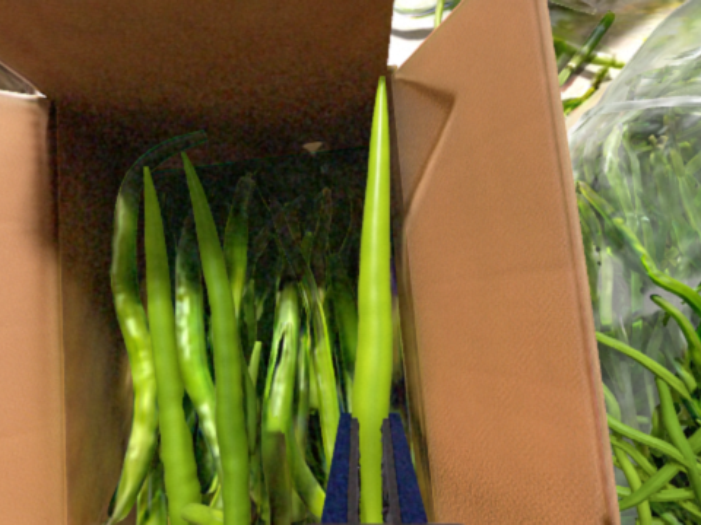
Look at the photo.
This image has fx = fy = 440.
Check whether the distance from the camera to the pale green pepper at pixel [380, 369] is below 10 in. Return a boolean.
true

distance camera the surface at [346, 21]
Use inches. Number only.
7.3

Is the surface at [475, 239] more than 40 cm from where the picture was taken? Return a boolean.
false

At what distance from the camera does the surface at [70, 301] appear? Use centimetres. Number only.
23.4

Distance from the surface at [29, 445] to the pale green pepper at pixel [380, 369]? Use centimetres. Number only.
18.0

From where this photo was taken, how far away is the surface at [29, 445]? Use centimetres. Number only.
21.2

